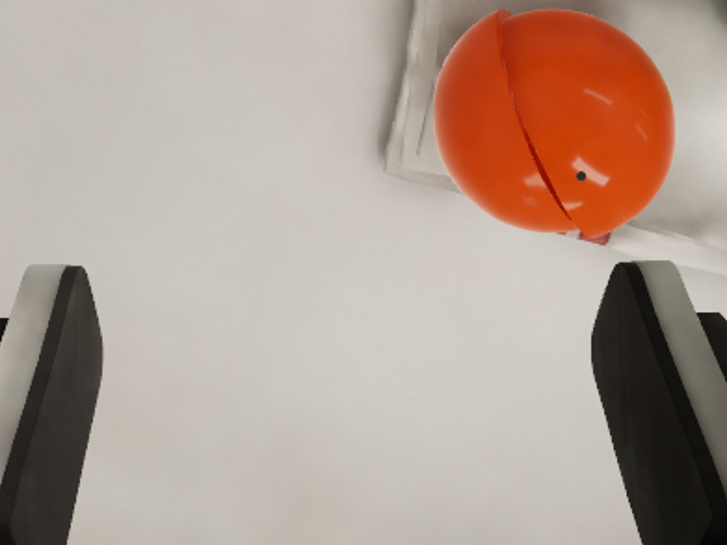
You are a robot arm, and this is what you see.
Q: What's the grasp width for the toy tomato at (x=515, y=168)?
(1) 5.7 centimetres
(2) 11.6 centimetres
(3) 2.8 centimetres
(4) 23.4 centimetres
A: 1
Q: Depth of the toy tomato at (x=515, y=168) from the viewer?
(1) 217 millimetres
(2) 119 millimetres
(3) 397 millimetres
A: 1
